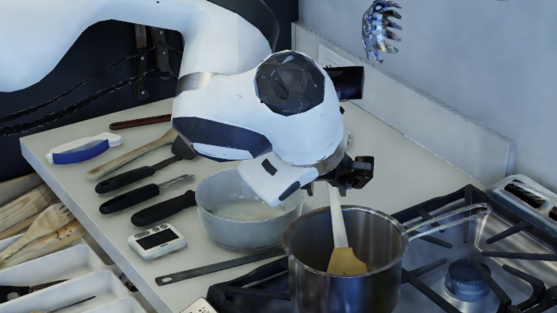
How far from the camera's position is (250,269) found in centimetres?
147.8

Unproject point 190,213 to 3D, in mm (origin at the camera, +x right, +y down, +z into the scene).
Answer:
(-149, 97, 1621)

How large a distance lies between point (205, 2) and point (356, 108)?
0.979 m

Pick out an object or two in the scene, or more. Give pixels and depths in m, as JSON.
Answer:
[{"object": "steel saucepan", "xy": [313, 255], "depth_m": 1.382}]

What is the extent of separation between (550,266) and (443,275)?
0.166m

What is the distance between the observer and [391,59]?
6.104ft

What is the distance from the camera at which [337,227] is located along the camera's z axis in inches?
52.53

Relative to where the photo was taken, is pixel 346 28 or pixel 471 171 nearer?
pixel 471 171

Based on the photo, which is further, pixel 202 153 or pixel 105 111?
pixel 105 111

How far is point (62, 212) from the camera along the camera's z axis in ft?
5.930

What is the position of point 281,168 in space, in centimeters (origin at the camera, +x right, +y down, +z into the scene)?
(0.4, 1.4, 106.8)

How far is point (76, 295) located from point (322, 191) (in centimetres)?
46.2

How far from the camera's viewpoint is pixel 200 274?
1.464m

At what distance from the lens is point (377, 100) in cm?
190.5

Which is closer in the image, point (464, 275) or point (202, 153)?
point (202, 153)

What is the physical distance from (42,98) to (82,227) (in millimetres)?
271

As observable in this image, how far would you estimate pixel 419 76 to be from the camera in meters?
1.801

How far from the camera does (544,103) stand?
1536mm
